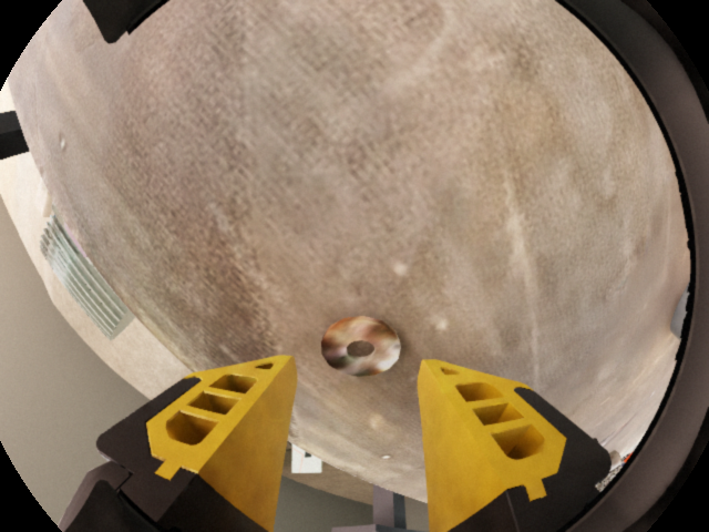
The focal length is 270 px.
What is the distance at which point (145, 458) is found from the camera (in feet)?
0.097

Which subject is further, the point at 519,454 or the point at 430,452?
the point at 430,452

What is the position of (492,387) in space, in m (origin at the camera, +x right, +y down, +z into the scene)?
(0.039, 0.034, 0.064)

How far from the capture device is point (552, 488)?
1.00 inches

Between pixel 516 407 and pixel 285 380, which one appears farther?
pixel 285 380

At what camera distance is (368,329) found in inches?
3.69

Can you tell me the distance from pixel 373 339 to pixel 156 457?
3.06 inches

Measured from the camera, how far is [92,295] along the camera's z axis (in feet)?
1.532

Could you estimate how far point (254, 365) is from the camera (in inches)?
3.09

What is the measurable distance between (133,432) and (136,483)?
1.5 centimetres

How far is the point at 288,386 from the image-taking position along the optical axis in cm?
8.5

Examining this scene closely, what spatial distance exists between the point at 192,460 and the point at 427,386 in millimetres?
71

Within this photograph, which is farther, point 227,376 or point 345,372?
point 345,372

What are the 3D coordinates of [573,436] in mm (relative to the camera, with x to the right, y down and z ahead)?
(45, 35, 36)

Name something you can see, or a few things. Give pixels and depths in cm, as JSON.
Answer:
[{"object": "flat washer", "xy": [341, 338], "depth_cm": 9.6}]

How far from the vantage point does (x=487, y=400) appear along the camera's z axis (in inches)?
2.24

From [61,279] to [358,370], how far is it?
869mm

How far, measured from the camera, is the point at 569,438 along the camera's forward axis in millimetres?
35
